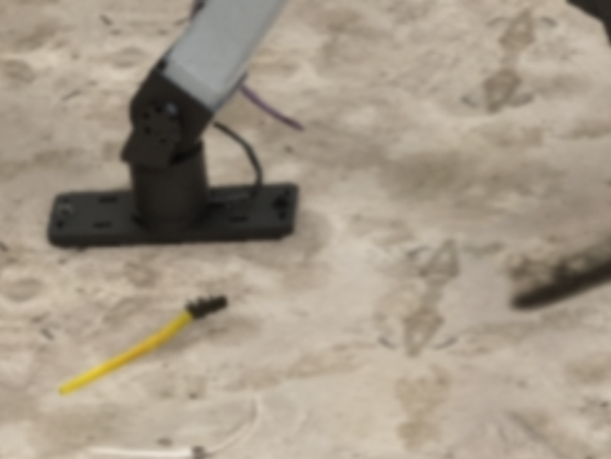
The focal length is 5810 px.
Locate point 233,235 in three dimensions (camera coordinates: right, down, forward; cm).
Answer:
(-5.8, 0.5, 463.9)

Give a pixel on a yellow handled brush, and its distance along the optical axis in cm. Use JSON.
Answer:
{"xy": [203, 308], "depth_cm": 453.9}

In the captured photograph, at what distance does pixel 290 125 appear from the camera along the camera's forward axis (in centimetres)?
466.1

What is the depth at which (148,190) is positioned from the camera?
4632 millimetres

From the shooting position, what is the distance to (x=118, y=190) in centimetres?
470.7

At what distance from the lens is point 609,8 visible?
4.36m

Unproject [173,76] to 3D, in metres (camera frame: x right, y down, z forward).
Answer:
(-0.104, -0.121, 4.565)

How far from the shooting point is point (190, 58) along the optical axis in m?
4.55

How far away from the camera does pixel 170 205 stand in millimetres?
4634

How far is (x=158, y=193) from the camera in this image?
4630mm

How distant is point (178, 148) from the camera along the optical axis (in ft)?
15.08
